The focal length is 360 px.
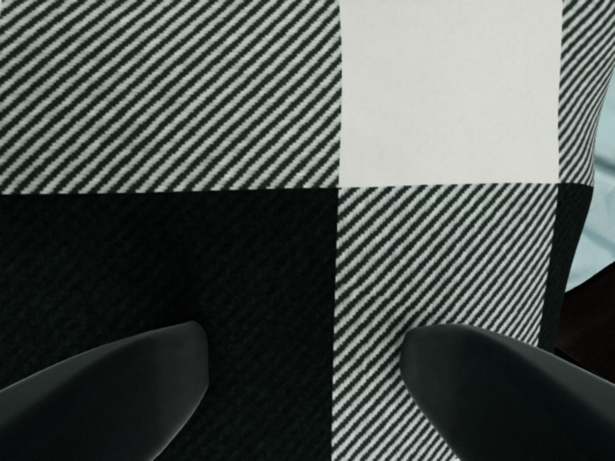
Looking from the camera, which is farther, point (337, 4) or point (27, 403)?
point (337, 4)

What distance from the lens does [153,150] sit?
9.5 centimetres

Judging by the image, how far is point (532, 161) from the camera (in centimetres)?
11.3

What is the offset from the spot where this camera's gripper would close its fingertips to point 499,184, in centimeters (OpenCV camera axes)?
(5.7, -4.6, 0.1)

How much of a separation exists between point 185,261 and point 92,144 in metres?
0.039

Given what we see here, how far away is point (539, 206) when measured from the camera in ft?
0.379

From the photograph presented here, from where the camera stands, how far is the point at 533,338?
0.124 m

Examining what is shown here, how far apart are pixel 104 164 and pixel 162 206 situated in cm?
1.9

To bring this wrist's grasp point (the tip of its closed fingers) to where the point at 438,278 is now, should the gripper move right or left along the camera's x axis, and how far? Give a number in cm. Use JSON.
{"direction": "right", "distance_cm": 3.8}

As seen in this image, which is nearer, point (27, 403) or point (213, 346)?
point (27, 403)

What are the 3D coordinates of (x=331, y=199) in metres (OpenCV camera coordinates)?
(0.007, -0.008, 0.098)

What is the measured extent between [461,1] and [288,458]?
0.143 metres

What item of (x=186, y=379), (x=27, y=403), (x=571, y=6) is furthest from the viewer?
(x=571, y=6)

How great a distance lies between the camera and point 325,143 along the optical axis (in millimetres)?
98

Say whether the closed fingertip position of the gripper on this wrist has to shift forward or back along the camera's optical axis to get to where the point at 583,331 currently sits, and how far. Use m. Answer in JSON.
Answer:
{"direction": "forward", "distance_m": 0.285}

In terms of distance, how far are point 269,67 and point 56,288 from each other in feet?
0.268

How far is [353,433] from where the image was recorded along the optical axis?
0.105m

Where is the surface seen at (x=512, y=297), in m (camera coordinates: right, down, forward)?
(0.066, 0.021, 0.115)

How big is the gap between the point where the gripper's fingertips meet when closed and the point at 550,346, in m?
0.096

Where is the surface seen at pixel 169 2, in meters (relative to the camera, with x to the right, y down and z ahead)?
(-0.039, -0.064, 0.101)

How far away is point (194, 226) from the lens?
95 mm

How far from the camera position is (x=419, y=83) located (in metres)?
0.101

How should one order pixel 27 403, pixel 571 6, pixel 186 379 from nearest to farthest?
1. pixel 27 403
2. pixel 186 379
3. pixel 571 6

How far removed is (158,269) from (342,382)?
0.060m

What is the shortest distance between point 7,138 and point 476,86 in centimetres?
13.0

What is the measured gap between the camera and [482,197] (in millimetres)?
107
